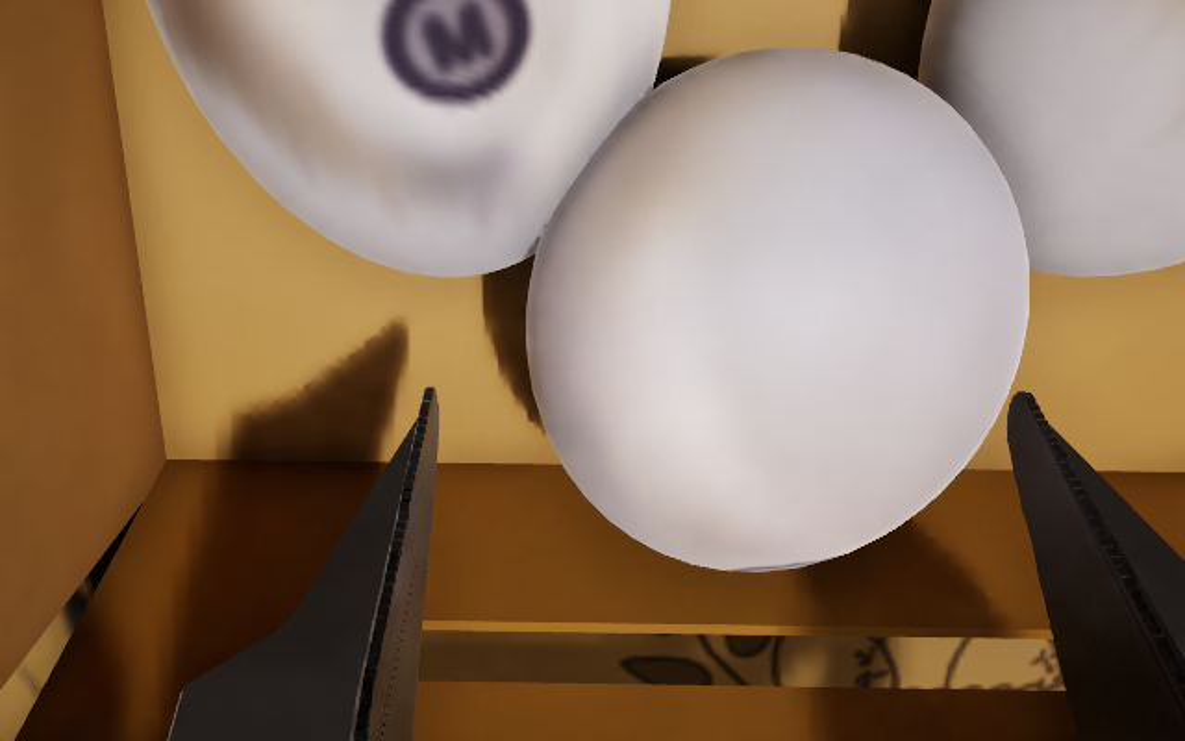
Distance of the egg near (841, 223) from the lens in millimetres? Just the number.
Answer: 86
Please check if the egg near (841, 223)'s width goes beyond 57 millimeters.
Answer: No
